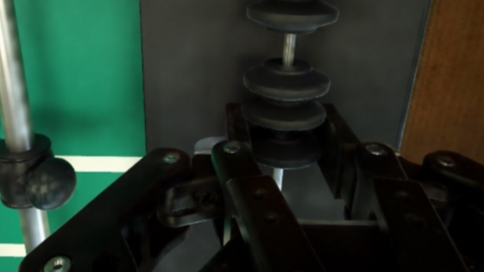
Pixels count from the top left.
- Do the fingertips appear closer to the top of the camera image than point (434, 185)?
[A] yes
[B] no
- A
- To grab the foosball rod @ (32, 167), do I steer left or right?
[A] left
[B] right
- A
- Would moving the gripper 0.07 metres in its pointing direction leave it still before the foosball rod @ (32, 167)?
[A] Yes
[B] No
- B
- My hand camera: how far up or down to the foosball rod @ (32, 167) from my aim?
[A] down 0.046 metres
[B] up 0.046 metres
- A
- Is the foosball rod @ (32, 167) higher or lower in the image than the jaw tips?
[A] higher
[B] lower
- B
